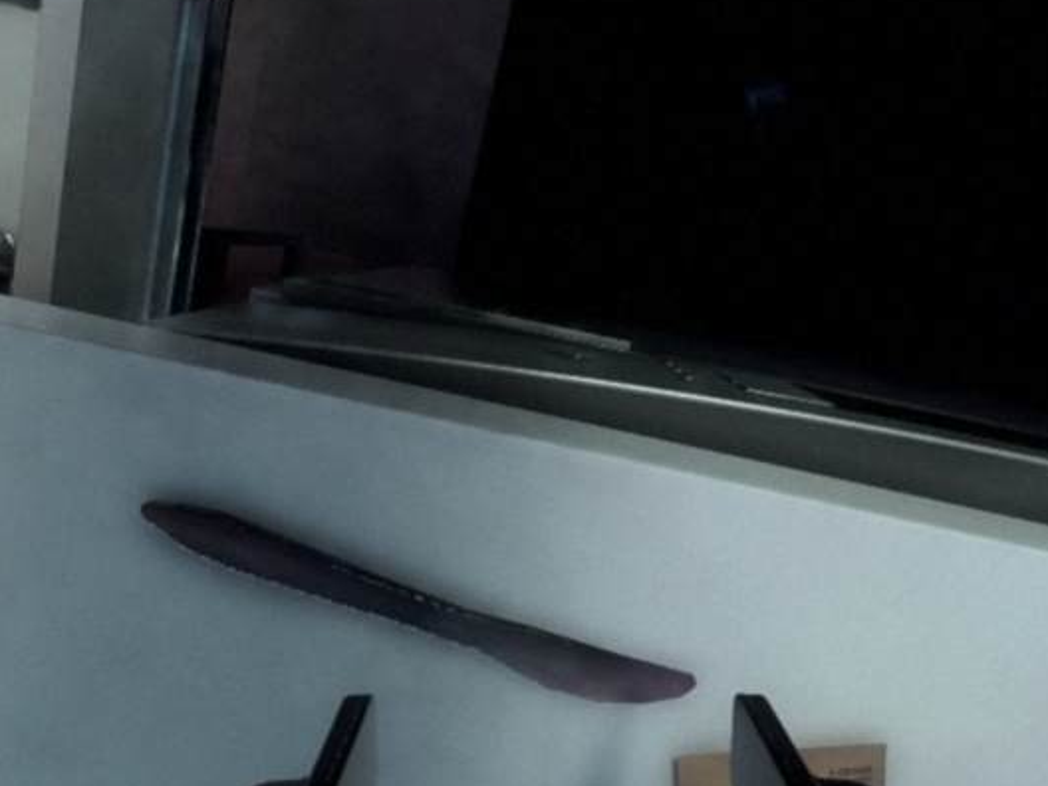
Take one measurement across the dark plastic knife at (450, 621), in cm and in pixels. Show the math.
Actual size ≈ 15.5 cm
Edges: (140, 514), (669, 698)
Apparent size = √((669 − 140)² + (698 − 514)²) = 560 px
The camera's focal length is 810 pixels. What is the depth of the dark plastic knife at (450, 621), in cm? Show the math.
Distance = focal length × actual size / apparent size = 810 × 15.5 / 560 = 22.4 cm
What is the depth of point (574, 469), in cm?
22.2
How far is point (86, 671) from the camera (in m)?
0.232
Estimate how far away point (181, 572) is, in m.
0.227
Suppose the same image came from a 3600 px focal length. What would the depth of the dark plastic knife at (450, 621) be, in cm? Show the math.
Distance = focal length × actual size / apparent size = 3600 × 15.5 / 560 = 99.6 cm
